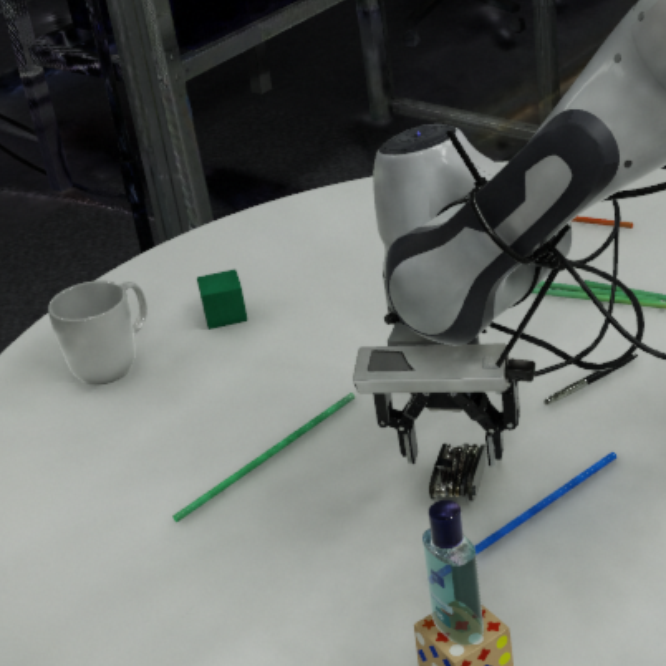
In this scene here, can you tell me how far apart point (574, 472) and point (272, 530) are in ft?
0.99

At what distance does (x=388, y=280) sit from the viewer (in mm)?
1077

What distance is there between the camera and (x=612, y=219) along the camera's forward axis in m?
1.77

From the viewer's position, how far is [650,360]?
1.49m

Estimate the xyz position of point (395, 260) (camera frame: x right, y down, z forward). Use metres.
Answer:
(0.049, -0.057, 1.068)

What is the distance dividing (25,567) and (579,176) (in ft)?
2.29

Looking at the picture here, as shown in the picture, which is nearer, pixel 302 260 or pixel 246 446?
pixel 246 446

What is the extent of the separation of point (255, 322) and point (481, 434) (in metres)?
0.38

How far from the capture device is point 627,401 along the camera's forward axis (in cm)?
142.6

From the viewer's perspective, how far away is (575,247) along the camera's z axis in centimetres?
172.1

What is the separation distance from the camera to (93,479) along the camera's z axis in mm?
1442

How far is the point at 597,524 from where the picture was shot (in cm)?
126.9

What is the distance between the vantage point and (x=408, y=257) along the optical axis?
1055 millimetres

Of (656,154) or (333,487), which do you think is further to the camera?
(333,487)

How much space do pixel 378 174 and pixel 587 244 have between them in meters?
0.64

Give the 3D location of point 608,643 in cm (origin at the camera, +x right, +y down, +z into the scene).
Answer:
(23.4, 26.4, 114.0)

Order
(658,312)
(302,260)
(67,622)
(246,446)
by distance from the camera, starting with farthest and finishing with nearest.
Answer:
(302,260) > (658,312) > (246,446) > (67,622)
